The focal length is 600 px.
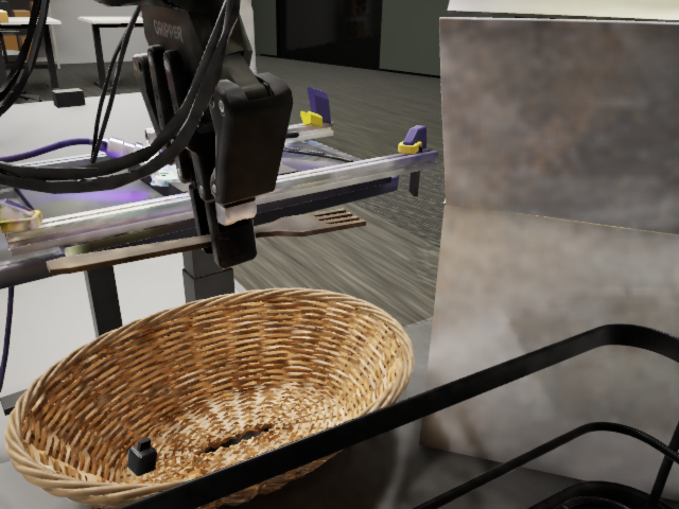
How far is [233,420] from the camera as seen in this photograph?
376 mm

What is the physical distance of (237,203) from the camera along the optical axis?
277 millimetres

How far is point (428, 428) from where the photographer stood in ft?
1.177

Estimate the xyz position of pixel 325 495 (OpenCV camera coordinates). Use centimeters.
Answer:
(-0.8, 13.3, 32.8)

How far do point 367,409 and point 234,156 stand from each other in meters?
0.146

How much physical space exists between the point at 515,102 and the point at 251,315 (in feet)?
0.801

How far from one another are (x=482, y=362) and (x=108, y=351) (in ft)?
0.722

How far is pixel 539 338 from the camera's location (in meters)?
0.315

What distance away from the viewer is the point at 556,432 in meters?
0.335

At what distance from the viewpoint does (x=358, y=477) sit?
0.340 meters

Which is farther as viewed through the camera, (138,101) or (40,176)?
(138,101)

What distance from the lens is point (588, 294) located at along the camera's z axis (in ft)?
0.977

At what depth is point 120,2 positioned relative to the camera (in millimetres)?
230

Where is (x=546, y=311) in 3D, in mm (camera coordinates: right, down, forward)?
(107, 29, 308)

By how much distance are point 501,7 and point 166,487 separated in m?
0.228

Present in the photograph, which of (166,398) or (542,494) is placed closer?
(542,494)

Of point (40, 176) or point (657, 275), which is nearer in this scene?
point (40, 176)
